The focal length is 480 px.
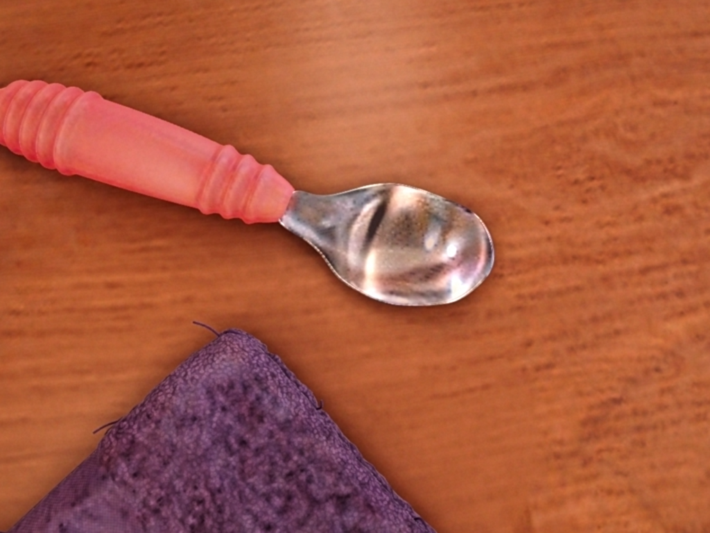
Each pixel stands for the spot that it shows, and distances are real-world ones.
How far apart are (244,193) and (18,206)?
6.2 centimetres

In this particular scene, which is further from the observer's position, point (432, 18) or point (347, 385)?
point (432, 18)

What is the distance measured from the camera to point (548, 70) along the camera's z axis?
0.139 metres

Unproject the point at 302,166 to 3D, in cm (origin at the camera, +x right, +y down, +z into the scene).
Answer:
(-1.4, -2.7, 12.9)

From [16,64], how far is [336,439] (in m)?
0.132

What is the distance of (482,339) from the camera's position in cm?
12.2

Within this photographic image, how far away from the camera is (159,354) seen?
0.117m

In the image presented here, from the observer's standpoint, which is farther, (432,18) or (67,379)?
(432,18)

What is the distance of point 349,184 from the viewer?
129mm

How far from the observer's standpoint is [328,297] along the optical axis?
122 mm

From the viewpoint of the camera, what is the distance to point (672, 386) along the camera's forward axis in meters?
0.122

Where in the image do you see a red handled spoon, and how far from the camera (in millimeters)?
[437,238], 120 millimeters

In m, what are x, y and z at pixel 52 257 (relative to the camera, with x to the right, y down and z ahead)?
(-0.077, -0.002, 0.121)

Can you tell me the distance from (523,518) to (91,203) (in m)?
0.133

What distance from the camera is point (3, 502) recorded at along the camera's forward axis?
10.9cm

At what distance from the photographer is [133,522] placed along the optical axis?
9.5 cm

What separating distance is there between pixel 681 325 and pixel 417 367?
0.071 m
